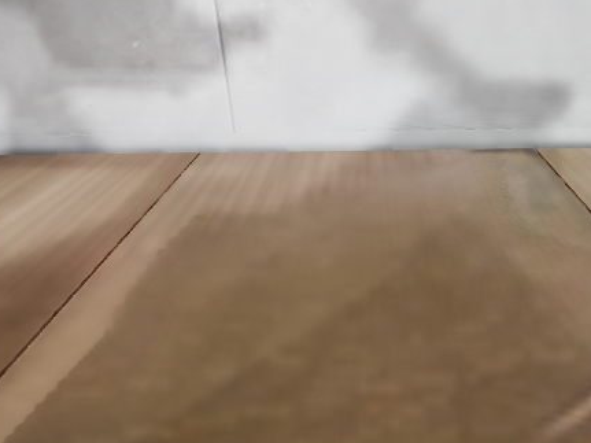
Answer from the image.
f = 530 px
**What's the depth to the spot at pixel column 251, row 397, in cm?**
35.2 centimetres.

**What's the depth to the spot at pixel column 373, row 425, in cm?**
31.5 centimetres.

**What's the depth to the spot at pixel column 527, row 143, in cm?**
86.6 centimetres.

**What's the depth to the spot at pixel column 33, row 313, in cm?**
47.4 centimetres.

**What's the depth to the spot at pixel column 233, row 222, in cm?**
61.4 centimetres.

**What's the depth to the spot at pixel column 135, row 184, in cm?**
75.0 centimetres.

